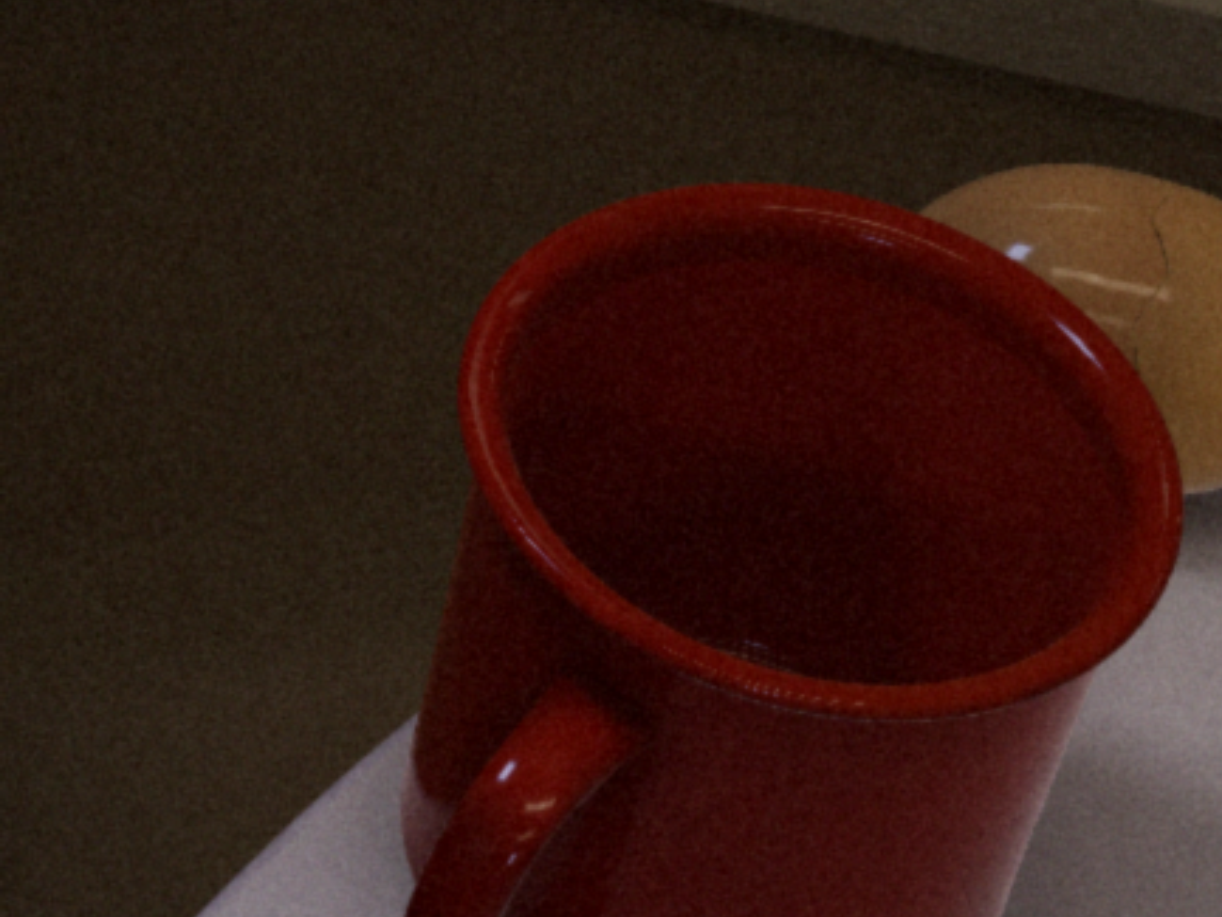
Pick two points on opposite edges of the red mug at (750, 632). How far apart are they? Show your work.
Actual size: about 8.3 cm
Edges: (449, 591), (1091, 680)
Size in pixels = sqrt((1091 - 449)^2 + (680 - 591)^2) = 648 px
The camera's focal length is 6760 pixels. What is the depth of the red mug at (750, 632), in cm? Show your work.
Depth = focal length * actual size / size in pixels = 6760 * 8.3 / 648 = 86.6 cm
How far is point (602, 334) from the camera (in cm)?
86.2
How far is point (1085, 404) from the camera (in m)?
0.856
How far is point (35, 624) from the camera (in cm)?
190.9
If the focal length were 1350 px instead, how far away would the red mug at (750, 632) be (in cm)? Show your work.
Depth = focal length * actual size / size in pixels = 1350 * 8.3 / 648 = 17.3 cm
